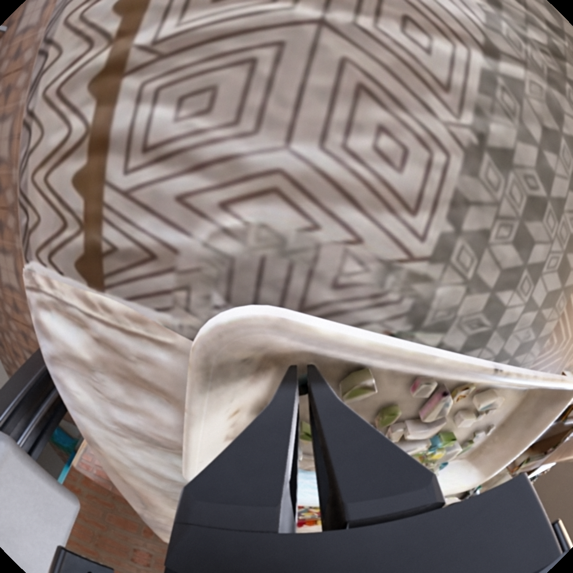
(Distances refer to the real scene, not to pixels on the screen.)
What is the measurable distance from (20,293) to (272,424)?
1.83 metres

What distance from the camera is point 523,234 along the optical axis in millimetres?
91

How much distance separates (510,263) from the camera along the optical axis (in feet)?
0.32

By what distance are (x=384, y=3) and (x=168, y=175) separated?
0.355 ft

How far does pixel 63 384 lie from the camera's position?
13.4 centimetres

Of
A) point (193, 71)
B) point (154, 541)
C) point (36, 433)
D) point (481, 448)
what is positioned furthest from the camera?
point (154, 541)

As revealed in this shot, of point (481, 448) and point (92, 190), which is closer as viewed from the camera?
point (92, 190)

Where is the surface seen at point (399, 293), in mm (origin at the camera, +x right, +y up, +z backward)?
(47, -3, -105)

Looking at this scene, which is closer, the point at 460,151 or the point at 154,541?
the point at 460,151

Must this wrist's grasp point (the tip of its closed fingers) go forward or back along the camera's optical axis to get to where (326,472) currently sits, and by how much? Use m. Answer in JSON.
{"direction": "back", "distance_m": 0.032}

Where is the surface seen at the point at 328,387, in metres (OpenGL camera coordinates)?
(0.014, -0.033, -0.083)

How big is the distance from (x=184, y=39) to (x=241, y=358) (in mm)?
121

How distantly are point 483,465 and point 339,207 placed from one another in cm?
26.5

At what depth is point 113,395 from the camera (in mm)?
134

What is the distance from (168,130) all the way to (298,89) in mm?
48

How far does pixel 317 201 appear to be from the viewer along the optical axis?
3.54 inches

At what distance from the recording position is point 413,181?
3.37 inches

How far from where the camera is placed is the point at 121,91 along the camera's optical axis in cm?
6.9

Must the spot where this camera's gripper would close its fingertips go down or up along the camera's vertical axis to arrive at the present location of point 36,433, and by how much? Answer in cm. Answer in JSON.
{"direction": "down", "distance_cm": 21.4}

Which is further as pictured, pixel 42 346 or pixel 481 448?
pixel 481 448

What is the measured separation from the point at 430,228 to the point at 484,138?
47 mm

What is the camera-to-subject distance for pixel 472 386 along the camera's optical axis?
0.391ft

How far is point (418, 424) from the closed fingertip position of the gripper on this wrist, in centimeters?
8.5

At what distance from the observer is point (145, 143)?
0.08 metres

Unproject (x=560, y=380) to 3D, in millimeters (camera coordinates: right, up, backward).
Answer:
(170, -58, -95)

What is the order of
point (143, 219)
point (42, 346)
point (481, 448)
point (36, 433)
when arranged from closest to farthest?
point (143, 219) < point (42, 346) < point (481, 448) < point (36, 433)

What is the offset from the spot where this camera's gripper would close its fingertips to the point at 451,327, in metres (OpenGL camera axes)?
(0.074, 0.018, -0.002)
